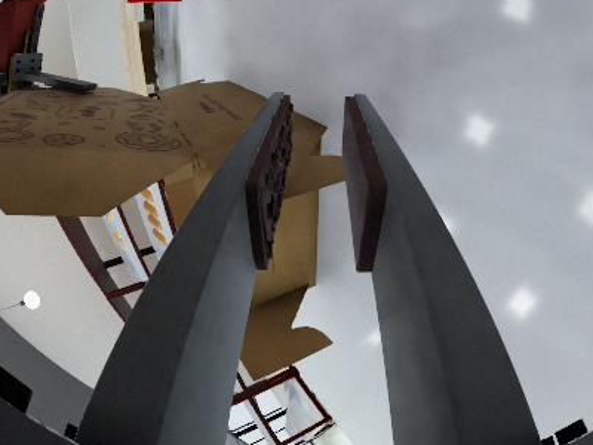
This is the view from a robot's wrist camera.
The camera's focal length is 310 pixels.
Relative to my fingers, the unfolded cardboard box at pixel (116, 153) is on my left.
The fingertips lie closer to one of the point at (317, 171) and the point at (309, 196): the point at (317, 171).
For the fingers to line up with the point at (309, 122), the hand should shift 0.6 cm left.
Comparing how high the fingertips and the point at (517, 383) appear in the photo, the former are higher.
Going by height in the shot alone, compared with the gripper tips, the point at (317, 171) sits lower.
